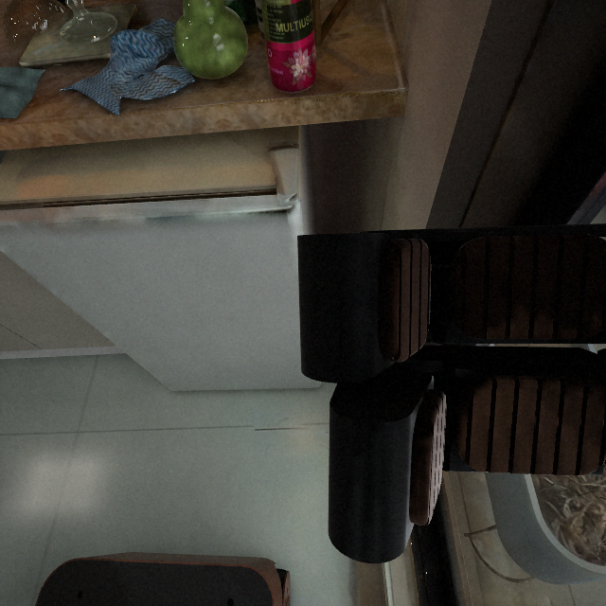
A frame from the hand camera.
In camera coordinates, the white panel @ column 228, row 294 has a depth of 0.712m.
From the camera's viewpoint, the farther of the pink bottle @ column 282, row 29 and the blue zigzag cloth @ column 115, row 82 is the blue zigzag cloth.
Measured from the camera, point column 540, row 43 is 0.276m away.
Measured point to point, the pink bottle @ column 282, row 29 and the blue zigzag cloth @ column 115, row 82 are 0.256m apart.
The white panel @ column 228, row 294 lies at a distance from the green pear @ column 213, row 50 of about 0.376m.
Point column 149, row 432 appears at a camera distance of 1.174m.
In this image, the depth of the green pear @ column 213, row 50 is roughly 0.493m.
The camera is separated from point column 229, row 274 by 0.654m.
